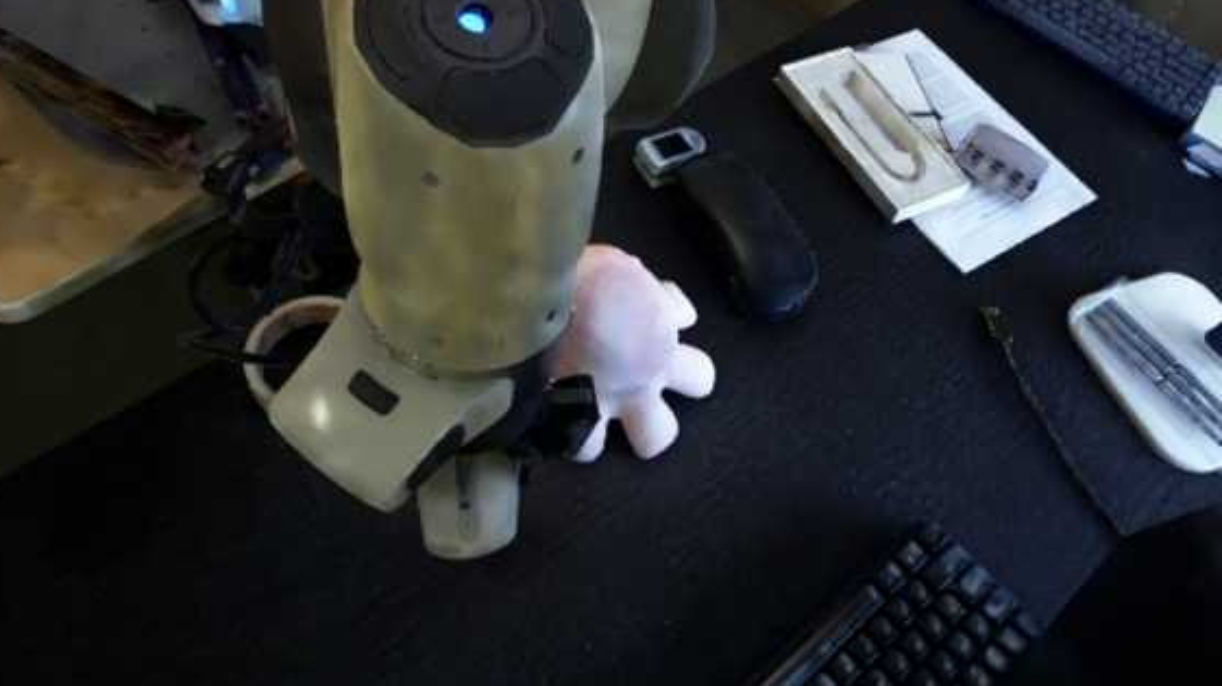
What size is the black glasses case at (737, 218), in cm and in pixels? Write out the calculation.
True size ≈ 16.8 cm
Edges: (696, 152), (796, 311)
Size in pixels = √((796 − 696)² + (311 − 152)²) = 188 px
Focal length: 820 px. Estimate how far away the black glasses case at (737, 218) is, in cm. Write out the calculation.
Depth = focal length × true size / size in pixels = 820 × 16.8 / 188 = 73.3 cm
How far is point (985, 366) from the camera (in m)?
0.709
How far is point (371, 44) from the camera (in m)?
0.222
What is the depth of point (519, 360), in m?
0.317
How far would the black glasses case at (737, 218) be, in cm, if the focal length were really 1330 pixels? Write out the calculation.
Depth = focal length × true size / size in pixels = 1330 × 16.8 / 188 = 118.9 cm
